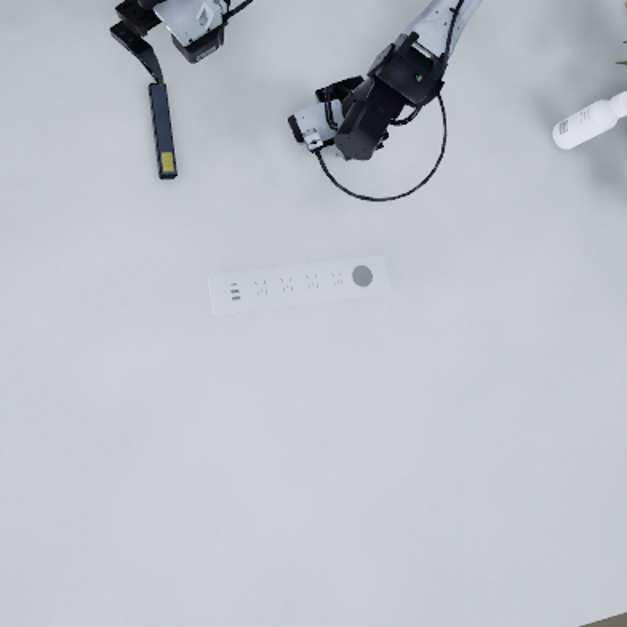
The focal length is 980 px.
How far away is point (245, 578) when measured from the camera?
1333mm

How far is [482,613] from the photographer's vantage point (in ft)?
4.798

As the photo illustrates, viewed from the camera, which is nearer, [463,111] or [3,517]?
[3,517]

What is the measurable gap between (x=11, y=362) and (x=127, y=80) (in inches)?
17.11

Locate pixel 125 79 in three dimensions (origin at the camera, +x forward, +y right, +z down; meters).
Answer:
(1.383, -0.271, -0.338)

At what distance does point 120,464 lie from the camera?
1.293 m

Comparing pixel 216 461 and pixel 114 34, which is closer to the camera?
pixel 114 34

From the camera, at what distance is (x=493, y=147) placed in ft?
5.300

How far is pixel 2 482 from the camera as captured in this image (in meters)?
1.232

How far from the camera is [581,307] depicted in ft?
5.343

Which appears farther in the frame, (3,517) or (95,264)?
(95,264)

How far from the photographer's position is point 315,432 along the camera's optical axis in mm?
1408

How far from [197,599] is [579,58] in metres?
1.120

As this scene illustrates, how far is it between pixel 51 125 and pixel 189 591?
2.149 feet

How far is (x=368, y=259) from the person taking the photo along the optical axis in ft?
4.871

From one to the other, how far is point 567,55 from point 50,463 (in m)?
1.116

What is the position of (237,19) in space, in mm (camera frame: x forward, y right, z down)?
(1470, -116, -450)
